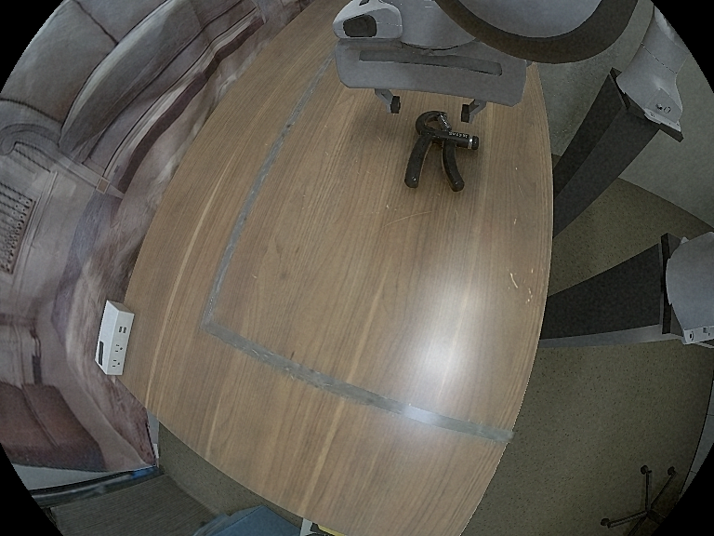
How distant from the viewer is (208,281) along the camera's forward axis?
0.398m

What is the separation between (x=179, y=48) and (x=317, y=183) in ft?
1.455

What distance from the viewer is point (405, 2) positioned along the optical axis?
13.5 centimetres

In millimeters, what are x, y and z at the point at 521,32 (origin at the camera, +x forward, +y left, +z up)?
(66, -65, 94)

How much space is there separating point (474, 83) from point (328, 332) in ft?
1.090

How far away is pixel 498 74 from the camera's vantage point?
0.194m

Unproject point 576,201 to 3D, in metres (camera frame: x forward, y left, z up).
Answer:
(0.738, -0.786, 0.238)

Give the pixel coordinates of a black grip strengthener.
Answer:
(457, 139)

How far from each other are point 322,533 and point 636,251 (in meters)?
2.056

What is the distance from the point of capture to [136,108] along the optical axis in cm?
35.2

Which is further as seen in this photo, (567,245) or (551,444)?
(567,245)

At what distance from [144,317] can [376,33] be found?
57.4 centimetres

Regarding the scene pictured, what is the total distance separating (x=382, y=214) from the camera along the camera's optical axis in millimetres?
368

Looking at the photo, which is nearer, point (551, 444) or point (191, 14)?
point (191, 14)

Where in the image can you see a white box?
[118,315]

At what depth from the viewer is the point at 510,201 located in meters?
0.336

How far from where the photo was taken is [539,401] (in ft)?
3.060

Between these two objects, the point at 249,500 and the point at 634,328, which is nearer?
the point at 634,328

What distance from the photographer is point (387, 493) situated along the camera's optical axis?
26.4cm
